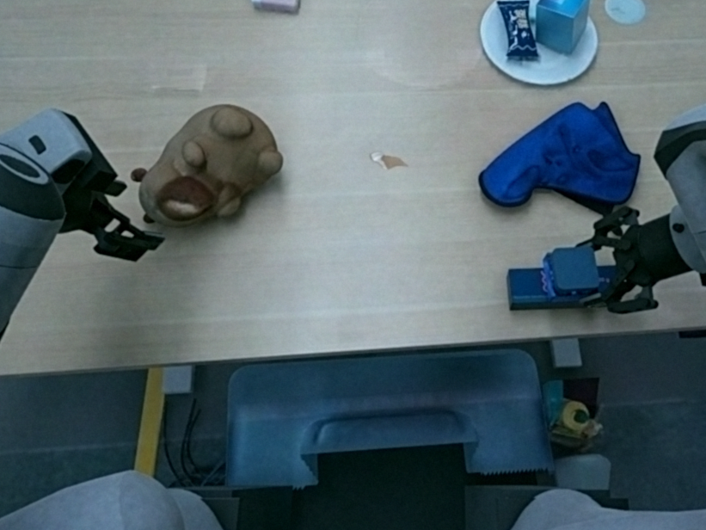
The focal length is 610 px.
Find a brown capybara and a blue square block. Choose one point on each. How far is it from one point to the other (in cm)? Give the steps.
Brown capybara: pixel (214, 169), depth ≈ 85.2 cm
Blue square block: pixel (567, 277), depth ≈ 81.6 cm
Difference in the image plane ≈ 50.7 cm
Depth difference = 85.2 - 81.6 = 3.6 cm
Distance = √(difference in the image plane² + depth difference²) = √(50.7² + 3.6²) = 50.8 cm
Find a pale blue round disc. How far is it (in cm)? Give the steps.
Position in the image: (622, 9)
Edges: (605, 7), (644, 7)
Size in the image = 644 - 605 = 39 px
True size ≈ 7.4 cm
Depth = focal length · true size / size in the image = 610 · 7.4 / 39 = 115.7 cm
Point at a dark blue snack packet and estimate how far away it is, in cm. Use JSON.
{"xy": [519, 26], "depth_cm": 106.3}
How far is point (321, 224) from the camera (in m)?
0.935
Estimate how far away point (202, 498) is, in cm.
77.0
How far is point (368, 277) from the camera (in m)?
0.908
